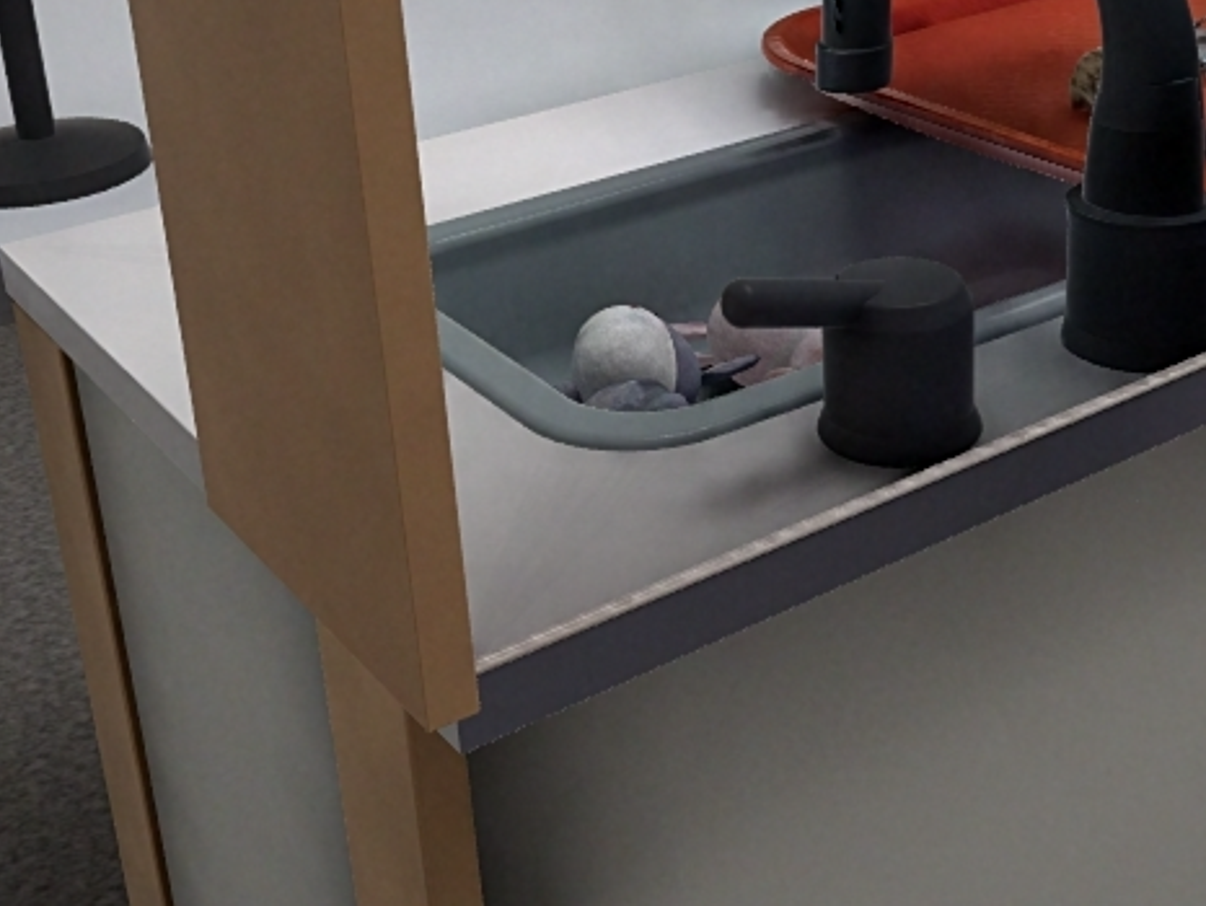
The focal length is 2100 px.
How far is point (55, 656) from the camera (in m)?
1.846
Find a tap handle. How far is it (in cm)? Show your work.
Pixel: (891, 330)
Edges: (842, 269), (869, 465)
Span in pixels = √((869 - 842)² + (465 - 269)²) = 198 px
Physical span ≈ 4.9 cm
Depth = focal length × physical span / span in pixels = 2100 × 4.9 / 198 = 52.0 cm
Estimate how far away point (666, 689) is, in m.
0.521
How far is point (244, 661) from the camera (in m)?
0.586
